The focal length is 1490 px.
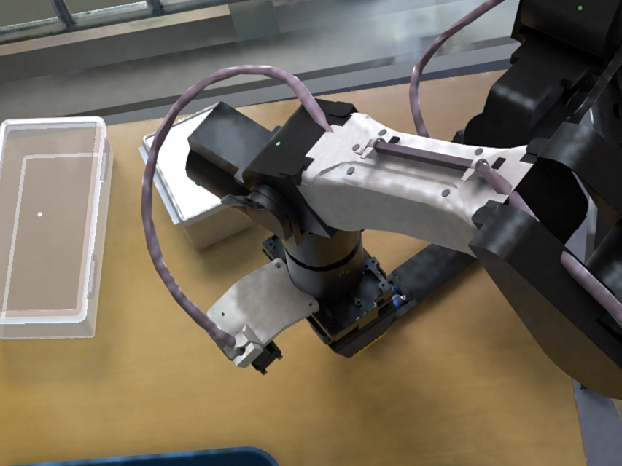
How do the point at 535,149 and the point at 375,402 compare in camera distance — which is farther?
the point at 375,402

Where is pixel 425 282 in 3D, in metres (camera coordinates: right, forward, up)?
(0.094, 1.229, -0.041)

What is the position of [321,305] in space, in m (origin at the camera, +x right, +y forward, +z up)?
(0.008, 1.100, -0.054)

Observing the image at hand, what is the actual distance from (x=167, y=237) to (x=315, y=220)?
0.367 meters

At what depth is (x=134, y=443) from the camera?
1.211 metres

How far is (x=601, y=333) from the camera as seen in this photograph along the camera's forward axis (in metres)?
0.778

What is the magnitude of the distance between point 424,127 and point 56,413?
15.64 inches

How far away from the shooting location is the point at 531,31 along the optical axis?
1.099 metres

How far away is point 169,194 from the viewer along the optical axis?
1245mm

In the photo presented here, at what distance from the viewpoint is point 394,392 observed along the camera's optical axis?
1204mm

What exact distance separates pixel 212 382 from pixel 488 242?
50.0cm

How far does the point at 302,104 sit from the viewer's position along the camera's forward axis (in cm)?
96.8

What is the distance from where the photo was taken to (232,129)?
1.033m

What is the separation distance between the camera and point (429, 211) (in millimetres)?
845

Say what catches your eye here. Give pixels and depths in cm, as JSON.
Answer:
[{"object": "clear plastic box", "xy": [31, 228], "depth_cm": 124.8}]

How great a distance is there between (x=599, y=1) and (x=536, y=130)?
101mm

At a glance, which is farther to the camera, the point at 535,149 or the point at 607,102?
the point at 607,102

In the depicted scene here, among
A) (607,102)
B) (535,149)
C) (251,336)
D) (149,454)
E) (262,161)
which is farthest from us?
(607,102)
